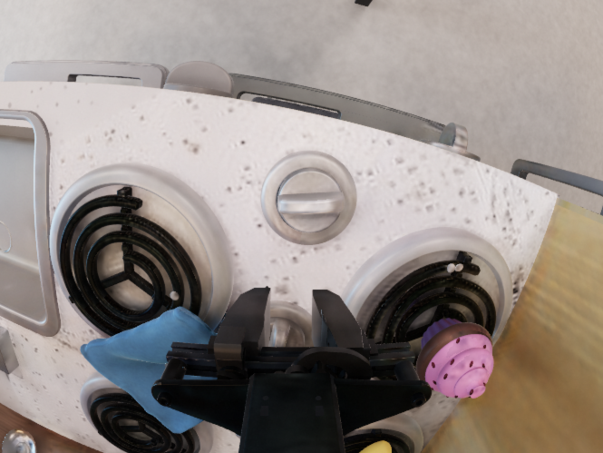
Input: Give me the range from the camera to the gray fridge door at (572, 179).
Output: Close to 22.2 centimetres.
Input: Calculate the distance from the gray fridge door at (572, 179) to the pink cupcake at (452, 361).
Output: That's roughly 21.2 centimetres.
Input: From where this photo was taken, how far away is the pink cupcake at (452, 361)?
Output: It's 15.2 centimetres away.
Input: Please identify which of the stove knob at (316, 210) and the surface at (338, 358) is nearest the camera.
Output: I'd say the surface at (338, 358).
